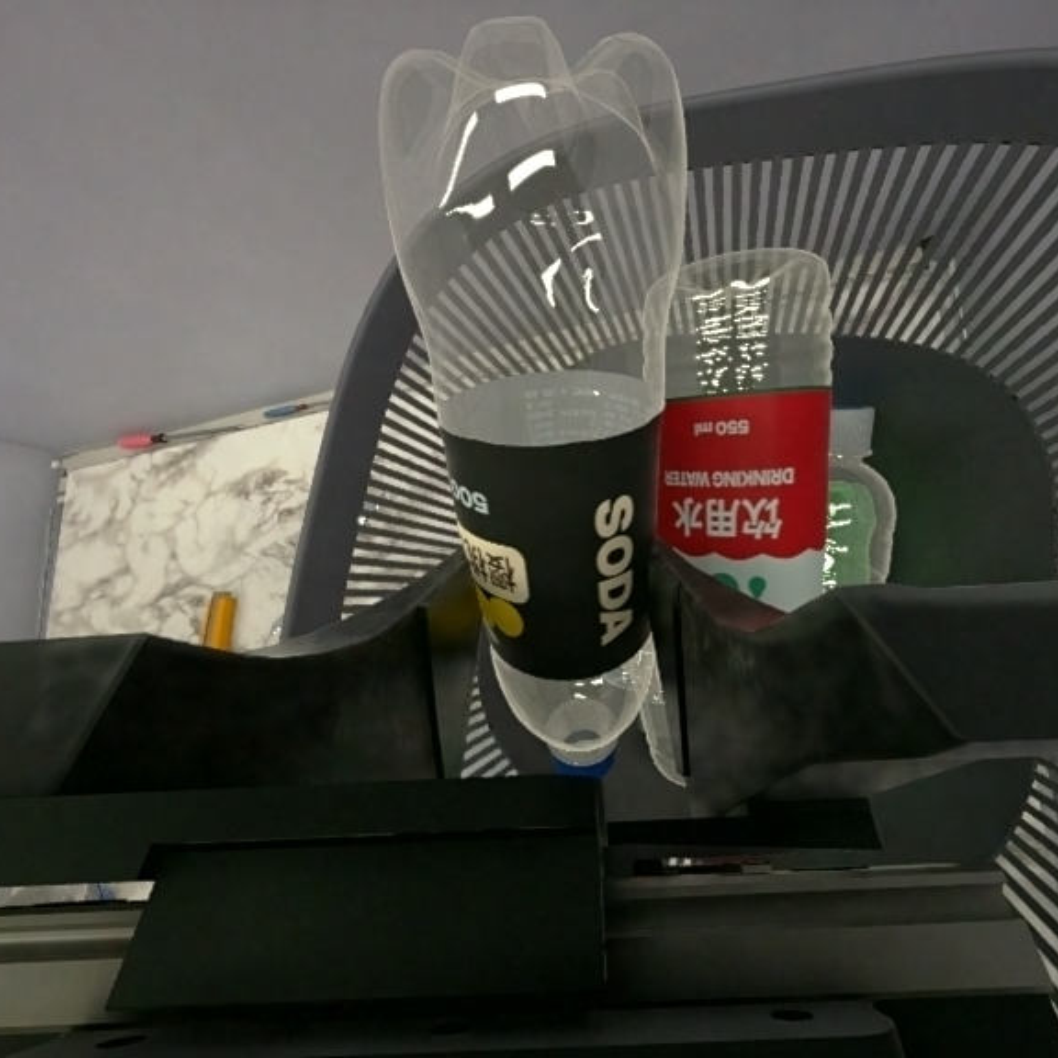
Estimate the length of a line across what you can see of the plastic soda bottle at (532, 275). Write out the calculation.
Real size ~ 16.7 cm
Edges: (532, 16), (532, 730)
Apparent size = 730 - 16 = 714 px
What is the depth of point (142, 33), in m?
0.23
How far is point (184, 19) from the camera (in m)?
0.22
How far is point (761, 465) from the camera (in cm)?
14.8
